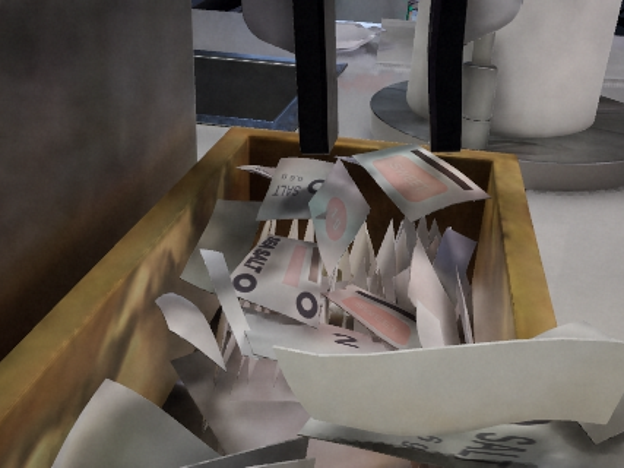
* **the spot at pixel column 379, row 160 or the salt packet at column 288, row 265 farther away:** the spot at pixel column 379, row 160
* **camera-to-spot at pixel column 263, row 130 distance:** 216 millimeters
* **the salt packet at column 288, row 265 → the spot at pixel column 276, row 380 length:** 26 millimeters
* **the spot at pixel column 357, row 367 camera distance:** 71 millimeters
* **the spot at pixel column 276, row 380 camera depth:** 150 millimeters
* **the spot at pixel column 357, row 367 ↔ the spot at pixel column 244, row 464 distance:** 39 millimeters
* **distance from the spot at pixel column 395, row 104 to the spot at pixel column 193, row 103:** 224 millimeters
* **measured depth of the spot at pixel column 244, row 464:** 101 millimeters
